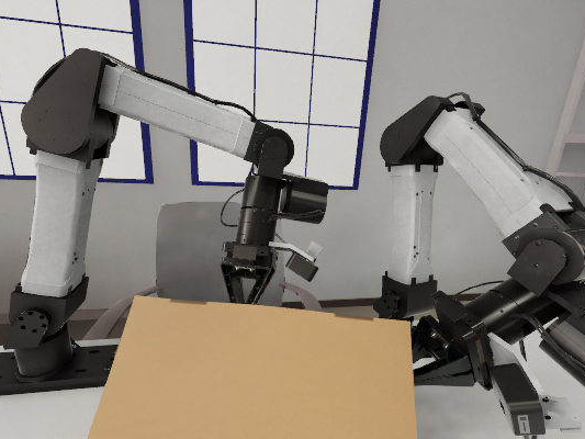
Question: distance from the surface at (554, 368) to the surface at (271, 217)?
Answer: I get 601 mm.

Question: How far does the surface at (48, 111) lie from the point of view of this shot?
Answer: 323 mm, roughly.

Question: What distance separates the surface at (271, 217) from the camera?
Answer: 408 mm or so.

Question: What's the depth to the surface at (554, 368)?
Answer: 517 mm or so.

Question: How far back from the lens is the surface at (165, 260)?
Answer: I'd estimate 1033 mm.

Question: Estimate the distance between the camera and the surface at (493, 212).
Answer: About 325 mm from the camera.

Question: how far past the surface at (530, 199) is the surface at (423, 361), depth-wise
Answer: The surface at (423, 361) sits 231 mm further back.

